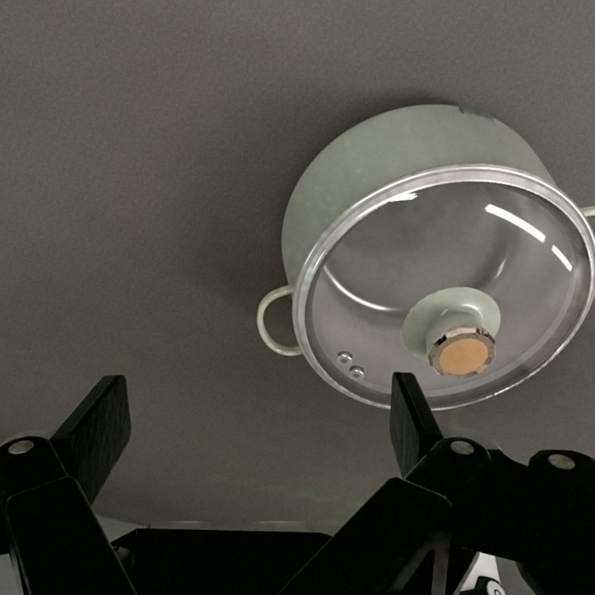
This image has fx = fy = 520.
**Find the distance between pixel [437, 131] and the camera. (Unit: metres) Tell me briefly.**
Pixel [437, 131] is at a depth of 0.392 metres.

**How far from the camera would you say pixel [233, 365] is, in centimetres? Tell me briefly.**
The range from the camera to pixel [233, 365] is 63.6 centimetres.

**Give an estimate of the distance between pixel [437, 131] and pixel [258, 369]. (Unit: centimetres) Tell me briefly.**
distance from pixel [437, 131] to pixel [258, 369] is roughly 36.1 centimetres

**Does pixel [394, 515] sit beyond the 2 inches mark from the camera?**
yes

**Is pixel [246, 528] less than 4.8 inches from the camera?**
yes

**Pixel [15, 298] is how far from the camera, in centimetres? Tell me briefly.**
The range from the camera to pixel [15, 298] is 56.8 centimetres.

